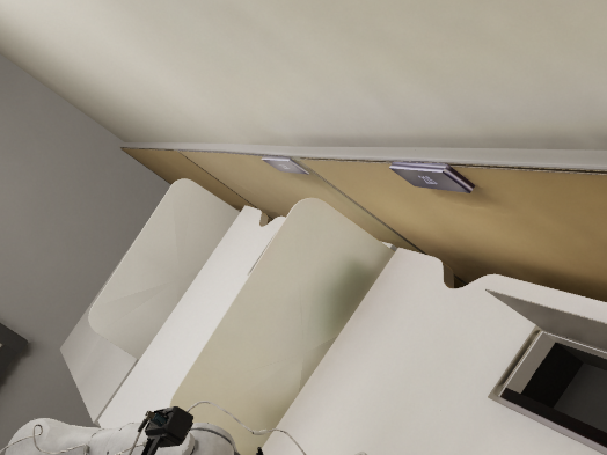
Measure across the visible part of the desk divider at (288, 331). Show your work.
Physical size ≈ 21.5 cm
Endpoints: (235, 296), (324, 355)
Apparent size = sqrt((324 - 235)^2 + (355 - 296)^2) = 107 px
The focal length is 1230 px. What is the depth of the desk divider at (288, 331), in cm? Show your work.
Depth = focal length * physical size / apparent size = 1230 * 21.5 / 107 = 247.1 cm
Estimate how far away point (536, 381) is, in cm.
174.8
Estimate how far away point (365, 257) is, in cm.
243.0
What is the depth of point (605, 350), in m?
1.572
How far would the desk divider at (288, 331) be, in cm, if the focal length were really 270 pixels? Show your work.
Depth = focal length * physical size / apparent size = 270 * 21.5 / 107 = 54.3 cm
